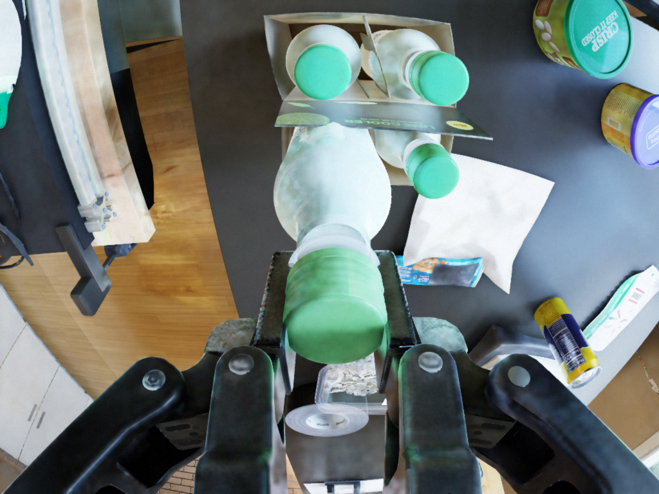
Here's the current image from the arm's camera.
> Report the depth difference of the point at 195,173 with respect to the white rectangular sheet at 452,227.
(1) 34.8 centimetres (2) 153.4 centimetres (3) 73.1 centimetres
3
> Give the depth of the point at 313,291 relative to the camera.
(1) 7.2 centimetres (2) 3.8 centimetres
1
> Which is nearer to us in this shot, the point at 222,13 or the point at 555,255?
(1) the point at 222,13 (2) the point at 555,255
1
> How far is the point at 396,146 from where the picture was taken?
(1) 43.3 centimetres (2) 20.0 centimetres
2
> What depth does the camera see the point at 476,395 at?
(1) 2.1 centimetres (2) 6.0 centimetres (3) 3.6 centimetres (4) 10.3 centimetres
2
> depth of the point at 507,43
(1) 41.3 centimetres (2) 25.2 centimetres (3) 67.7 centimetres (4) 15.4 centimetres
2
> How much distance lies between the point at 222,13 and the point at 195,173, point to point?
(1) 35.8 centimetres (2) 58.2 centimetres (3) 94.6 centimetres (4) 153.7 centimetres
3
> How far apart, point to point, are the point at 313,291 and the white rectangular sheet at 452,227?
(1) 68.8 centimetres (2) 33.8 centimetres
2
